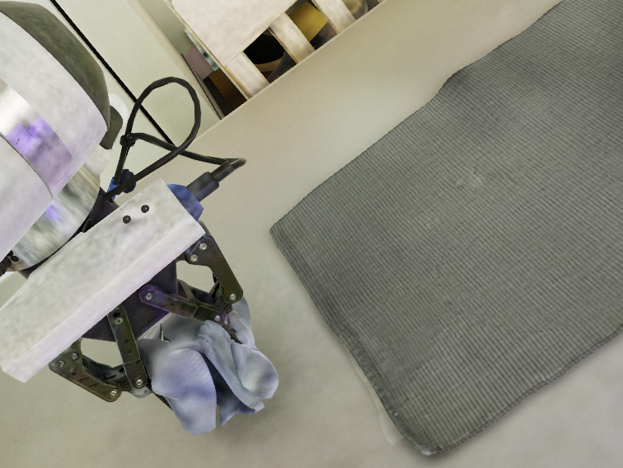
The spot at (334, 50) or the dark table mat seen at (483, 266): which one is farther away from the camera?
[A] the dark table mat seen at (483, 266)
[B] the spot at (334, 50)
[B]
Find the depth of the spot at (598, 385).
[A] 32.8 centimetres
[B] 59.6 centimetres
[B]
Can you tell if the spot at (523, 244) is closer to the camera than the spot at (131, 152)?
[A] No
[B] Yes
[B]
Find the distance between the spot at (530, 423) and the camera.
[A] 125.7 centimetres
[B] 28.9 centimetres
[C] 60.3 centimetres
[C]
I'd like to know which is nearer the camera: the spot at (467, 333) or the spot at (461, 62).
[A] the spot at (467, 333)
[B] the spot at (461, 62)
[A]
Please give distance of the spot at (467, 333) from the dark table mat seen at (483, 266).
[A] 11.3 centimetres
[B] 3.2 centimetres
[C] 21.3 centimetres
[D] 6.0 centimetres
[D]
